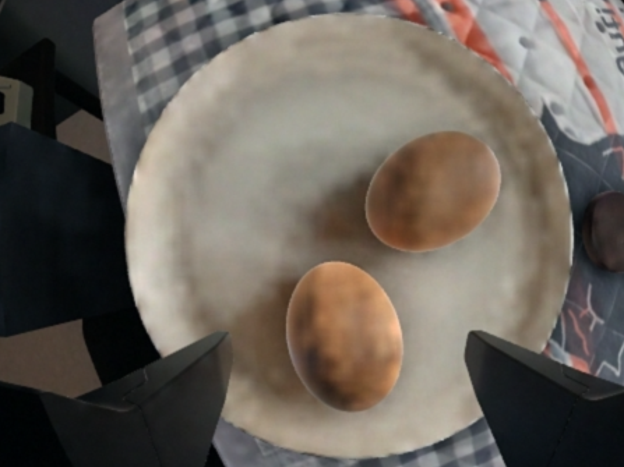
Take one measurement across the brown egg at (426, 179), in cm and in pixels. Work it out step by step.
Physical size ≈ 4.1 cm
Opposite edges: (407, 142), (457, 240)
Size in the image = sqrt((457 - 407)^2 + (240 - 142)^2) = 110 px
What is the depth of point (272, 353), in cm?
16.4
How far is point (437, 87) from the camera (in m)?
0.16
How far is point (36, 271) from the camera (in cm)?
19.9
